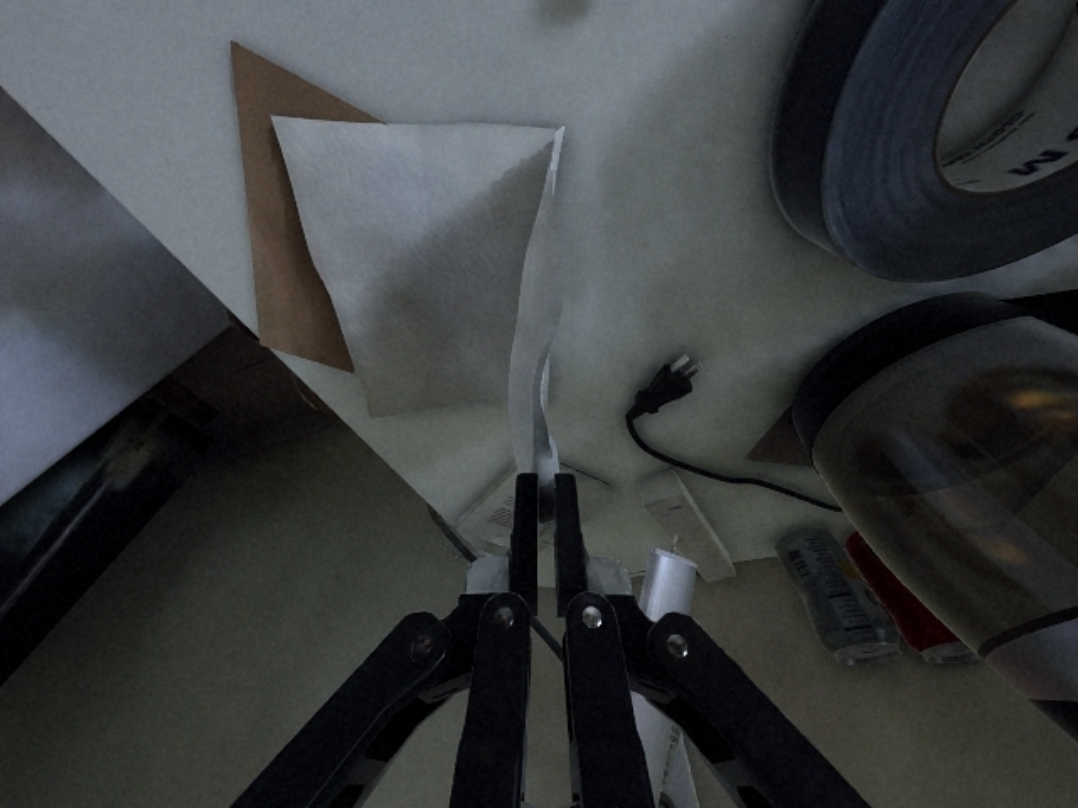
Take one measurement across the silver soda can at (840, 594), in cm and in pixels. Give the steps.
True size ≈ 6.6 cm
Endpoints: (808, 616), (864, 580)
Size in pixels = √((864 - 808)² + (616 - 580)²) = 67 px
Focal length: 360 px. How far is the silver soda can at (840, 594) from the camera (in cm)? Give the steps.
Distance from the camera = focal length · true size / size in pixels = 360 · 6.6 / 67 = 35.5 cm
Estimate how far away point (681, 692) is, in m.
0.075
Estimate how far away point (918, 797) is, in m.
0.315
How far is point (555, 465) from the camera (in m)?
0.117
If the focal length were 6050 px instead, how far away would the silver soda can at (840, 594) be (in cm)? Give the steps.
Distance from the camera = focal length · true size / size in pixels = 6050 · 6.6 / 67 = 596.0 cm
